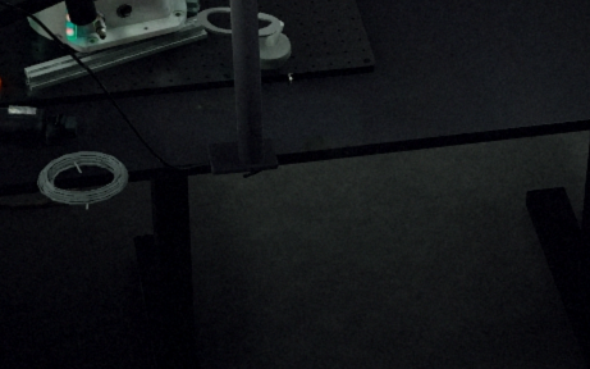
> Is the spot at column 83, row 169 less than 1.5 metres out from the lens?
No.
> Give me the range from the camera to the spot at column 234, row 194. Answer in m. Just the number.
4.26
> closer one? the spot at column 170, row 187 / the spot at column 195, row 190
spot at column 170, row 187
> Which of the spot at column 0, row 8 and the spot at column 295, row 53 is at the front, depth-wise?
spot at column 0, row 8
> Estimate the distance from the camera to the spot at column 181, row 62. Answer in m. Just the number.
3.34
